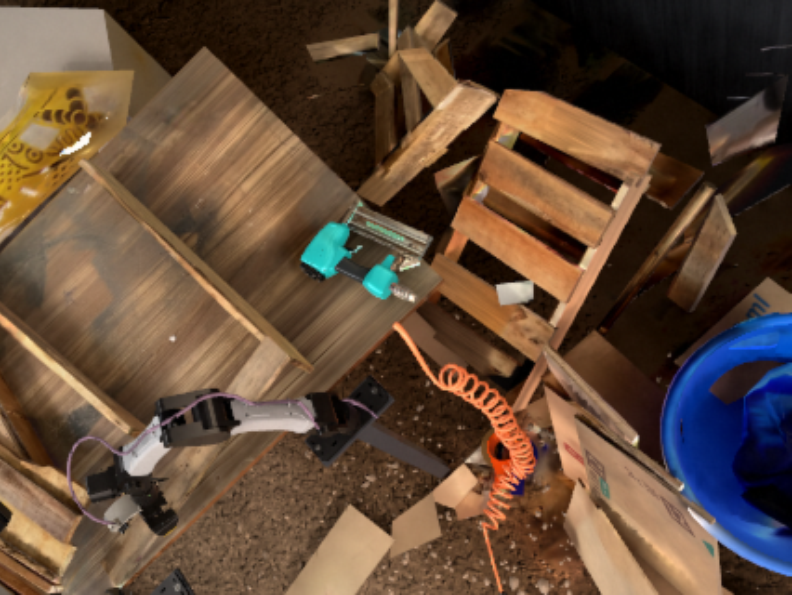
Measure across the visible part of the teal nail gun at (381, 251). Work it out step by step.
True size ≈ 24.8 cm
Edge pixels: (317, 234), (419, 261)
Size in pixels = √((419 - 317)² + (261 - 234)²) = 106 px
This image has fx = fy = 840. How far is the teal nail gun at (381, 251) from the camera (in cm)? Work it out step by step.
Distance = focal length × true size / size in pixels = 840 × 24.8 / 106 = 196.5 cm
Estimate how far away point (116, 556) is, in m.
1.939
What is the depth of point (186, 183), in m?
2.243
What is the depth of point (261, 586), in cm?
258.4
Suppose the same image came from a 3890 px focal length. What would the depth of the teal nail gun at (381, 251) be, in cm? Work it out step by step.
Distance = focal length × true size / size in pixels = 3890 × 24.8 / 106 = 910.1 cm
